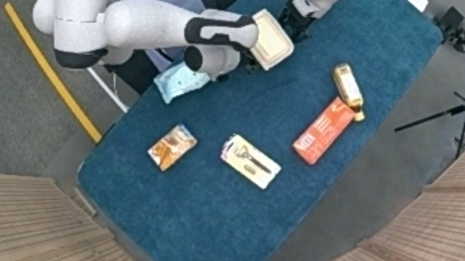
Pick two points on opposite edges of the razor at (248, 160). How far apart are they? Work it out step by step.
Physical span ≈ 19.6 cm
Endpoints: (225, 143), (271, 178)
Span in pixels = √((271 − 225)² + (178 − 143)²) = 58 px
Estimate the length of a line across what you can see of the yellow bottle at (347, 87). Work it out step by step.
Physical span ≈ 17.9 cm
Endpoints: (339, 65), (357, 113)
Span in pixels = √((357 − 339)² + (113 − 65)²) = 51 px
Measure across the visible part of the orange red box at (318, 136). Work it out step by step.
Physical span ≈ 23.4 cm
Endpoints: (300, 156), (347, 106)
Span in pixels = √((347 − 300)² + (156 − 106)²) = 69 px
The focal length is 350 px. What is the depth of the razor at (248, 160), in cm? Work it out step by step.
Depth = focal length × physical span / span in pixels = 350 × 19.6 / 58 = 118.3 cm
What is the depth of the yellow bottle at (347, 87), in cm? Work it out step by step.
Depth = focal length × physical span / span in pixels = 350 × 17.9 / 51 = 122.8 cm
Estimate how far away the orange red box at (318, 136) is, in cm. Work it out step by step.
Depth = focal length × physical span / span in pixels = 350 × 23.4 / 69 = 118.7 cm
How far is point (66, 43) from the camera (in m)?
0.59
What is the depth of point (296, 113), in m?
1.21
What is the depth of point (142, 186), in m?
1.12
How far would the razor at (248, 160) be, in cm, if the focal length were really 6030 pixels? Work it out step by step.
Depth = focal length × physical span / span in pixels = 6030 × 19.6 / 58 = 2037.7 cm
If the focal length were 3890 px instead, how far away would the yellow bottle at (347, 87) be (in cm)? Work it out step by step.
Depth = focal length × physical span / span in pixels = 3890 × 17.9 / 51 = 1365.3 cm
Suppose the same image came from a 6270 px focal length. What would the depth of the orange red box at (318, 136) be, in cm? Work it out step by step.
Depth = focal length × physical span / span in pixels = 6270 × 23.4 / 69 = 2126.3 cm
